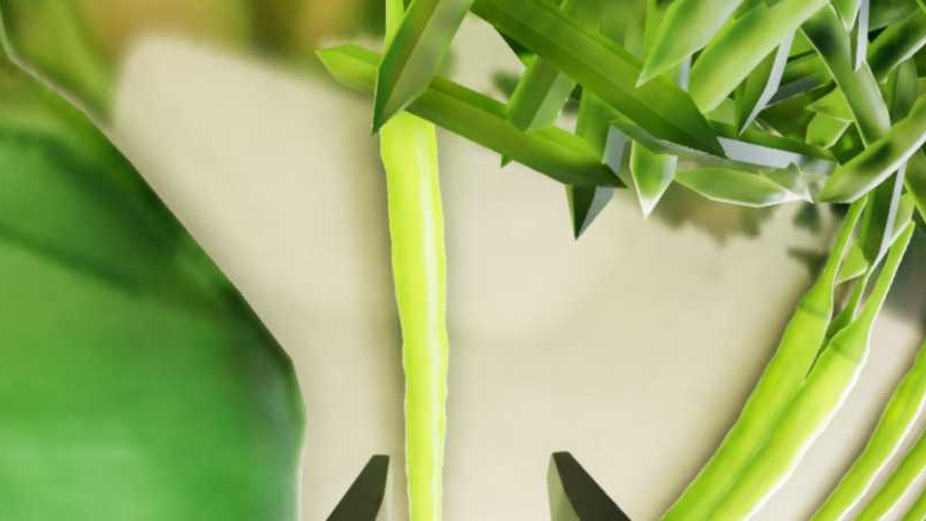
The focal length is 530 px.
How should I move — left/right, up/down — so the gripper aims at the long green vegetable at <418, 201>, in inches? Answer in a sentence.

Pointing the fingers straight at the long green vegetable at <418, 201> calls for a shift of 0.5in left and 2.0in up.

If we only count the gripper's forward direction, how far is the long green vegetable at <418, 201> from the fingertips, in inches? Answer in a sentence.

Looking down the gripper's axis, the fingertips are behind the long green vegetable at <418, 201> by 2.0in.

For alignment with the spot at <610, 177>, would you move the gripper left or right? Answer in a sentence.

To line up with the spot at <610, 177>, the gripper must shift right.

